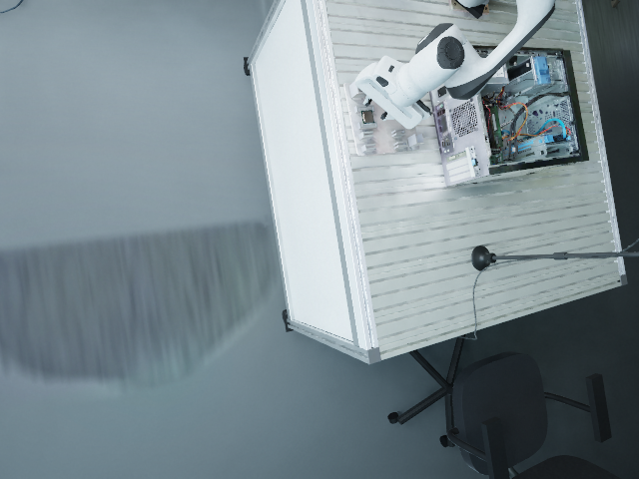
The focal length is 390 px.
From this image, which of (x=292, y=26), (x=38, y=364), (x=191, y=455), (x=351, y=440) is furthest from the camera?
(x=351, y=440)

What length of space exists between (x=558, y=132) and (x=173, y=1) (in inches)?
64.47

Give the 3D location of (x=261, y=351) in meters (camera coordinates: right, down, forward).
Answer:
(-0.264, 0.508, 1.754)

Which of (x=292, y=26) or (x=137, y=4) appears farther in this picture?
(x=137, y=4)

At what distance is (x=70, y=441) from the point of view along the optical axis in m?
1.451

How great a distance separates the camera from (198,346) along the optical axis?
165.1cm

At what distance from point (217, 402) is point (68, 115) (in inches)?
51.73

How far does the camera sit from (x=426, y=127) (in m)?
1.202

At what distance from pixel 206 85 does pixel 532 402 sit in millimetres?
2037

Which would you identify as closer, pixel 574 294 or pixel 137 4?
pixel 574 294

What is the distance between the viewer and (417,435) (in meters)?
2.051

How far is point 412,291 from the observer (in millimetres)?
1142

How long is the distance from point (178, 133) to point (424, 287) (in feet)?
4.002

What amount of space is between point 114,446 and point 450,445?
1.590m

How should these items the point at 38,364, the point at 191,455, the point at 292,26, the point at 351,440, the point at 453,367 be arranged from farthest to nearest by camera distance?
1. the point at 453,367
2. the point at 351,440
3. the point at 191,455
4. the point at 38,364
5. the point at 292,26

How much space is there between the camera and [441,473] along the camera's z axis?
6.871 ft

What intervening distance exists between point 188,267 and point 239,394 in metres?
0.599

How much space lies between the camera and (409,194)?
1161mm

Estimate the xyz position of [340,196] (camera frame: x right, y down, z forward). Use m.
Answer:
(0.060, -0.121, 1.083)

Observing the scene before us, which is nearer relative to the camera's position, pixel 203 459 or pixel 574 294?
pixel 574 294

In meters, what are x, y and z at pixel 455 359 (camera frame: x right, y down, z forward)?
(0.718, 0.634, 2.044)

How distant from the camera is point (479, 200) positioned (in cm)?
126.9

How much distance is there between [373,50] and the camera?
1.144 meters
